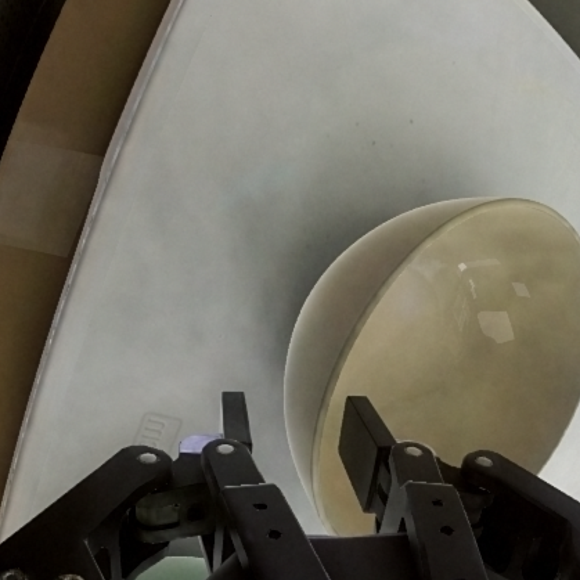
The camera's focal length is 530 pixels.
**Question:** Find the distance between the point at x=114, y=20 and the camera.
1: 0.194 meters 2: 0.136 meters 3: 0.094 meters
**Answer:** 1

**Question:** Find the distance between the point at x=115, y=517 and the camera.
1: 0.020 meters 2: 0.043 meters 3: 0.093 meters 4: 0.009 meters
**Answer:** 3

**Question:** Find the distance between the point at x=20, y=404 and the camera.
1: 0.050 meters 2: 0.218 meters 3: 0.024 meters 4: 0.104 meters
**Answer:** 2

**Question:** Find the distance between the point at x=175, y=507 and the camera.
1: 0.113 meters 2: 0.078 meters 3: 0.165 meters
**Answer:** 1

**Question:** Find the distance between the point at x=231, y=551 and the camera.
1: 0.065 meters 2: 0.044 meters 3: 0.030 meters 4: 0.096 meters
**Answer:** 4

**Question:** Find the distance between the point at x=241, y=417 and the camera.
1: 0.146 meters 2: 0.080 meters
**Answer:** 1

